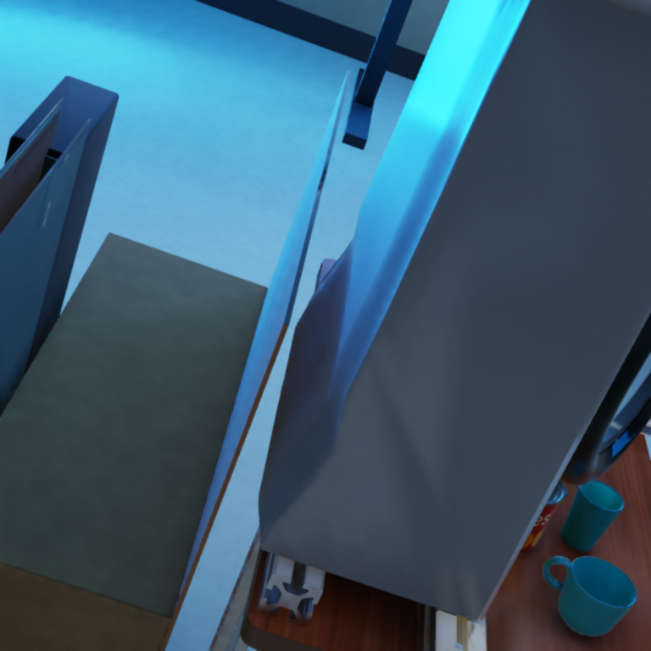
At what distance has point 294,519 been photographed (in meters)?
0.863

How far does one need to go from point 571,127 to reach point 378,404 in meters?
0.220

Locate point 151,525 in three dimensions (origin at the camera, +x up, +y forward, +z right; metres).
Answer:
(-0.186, 1.159, -0.161)

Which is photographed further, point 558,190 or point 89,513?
point 89,513

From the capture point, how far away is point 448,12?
3.202 ft

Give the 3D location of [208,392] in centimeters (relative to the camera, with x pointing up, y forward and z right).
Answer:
(-7.4, 137.0, -12.9)

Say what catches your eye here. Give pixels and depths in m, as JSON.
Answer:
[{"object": "turquoise mug", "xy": [593, 587], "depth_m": 1.011}, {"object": "teal cup", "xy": [592, 507], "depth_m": 1.058}, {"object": "grey-green rectangular slab", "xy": [80, 509], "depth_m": 1.146}]

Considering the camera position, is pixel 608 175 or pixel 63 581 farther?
pixel 63 581

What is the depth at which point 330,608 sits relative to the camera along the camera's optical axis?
36.23 inches

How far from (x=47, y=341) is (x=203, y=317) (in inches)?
8.50

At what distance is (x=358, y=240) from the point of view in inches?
39.62

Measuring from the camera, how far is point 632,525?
1.150 metres

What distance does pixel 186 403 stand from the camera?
1.339 meters

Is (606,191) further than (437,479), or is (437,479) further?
(437,479)

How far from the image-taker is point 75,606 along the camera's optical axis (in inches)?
42.19

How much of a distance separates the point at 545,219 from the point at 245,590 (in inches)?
29.69

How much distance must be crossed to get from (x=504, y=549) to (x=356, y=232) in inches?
12.54

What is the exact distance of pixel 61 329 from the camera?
4.523 feet
